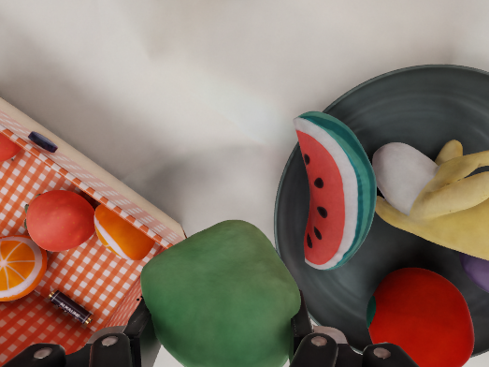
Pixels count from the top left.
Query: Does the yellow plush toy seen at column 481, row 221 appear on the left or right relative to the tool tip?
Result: right
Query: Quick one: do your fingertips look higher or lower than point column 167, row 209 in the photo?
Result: lower
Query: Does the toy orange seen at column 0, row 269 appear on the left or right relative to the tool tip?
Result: left
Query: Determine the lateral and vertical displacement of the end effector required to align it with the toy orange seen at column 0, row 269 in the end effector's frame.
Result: 194 mm left; 40 mm down
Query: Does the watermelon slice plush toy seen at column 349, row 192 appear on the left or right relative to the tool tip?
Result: right
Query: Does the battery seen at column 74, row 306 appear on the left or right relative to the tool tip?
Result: left
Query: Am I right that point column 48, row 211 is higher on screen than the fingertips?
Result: yes
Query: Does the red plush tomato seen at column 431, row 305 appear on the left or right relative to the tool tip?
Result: right
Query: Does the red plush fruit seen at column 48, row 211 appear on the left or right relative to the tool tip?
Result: left
